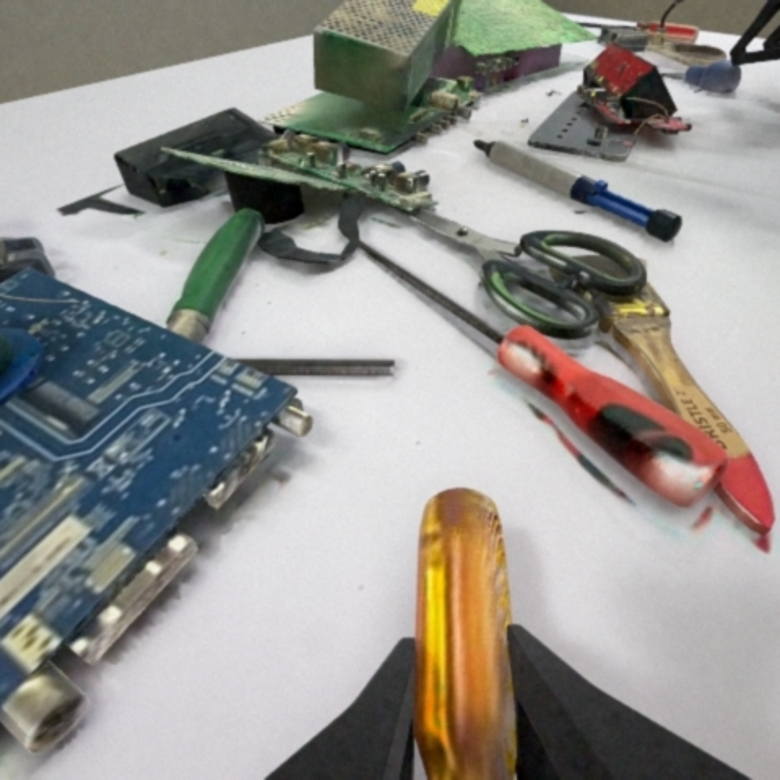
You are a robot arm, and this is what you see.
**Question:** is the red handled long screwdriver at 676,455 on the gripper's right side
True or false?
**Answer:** true

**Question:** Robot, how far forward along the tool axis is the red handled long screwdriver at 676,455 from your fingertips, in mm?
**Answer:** 67 millimeters

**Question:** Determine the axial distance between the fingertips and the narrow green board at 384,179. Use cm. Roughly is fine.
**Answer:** 25 centimeters

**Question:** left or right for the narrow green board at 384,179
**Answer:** left

